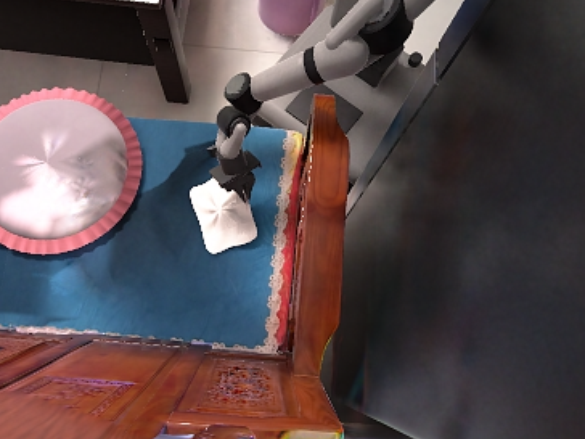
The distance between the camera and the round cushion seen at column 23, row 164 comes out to 104.1 centimeters.
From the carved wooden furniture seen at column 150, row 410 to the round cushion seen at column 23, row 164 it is 77.3 centimeters.
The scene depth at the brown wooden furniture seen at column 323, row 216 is 87.3 centimeters.
